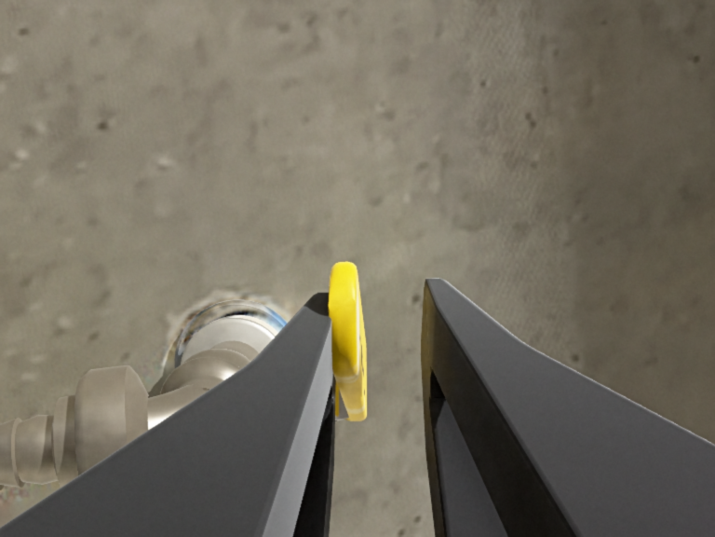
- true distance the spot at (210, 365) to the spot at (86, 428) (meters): 0.04
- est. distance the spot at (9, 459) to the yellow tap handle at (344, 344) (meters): 0.08
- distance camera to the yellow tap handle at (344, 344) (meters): 0.10
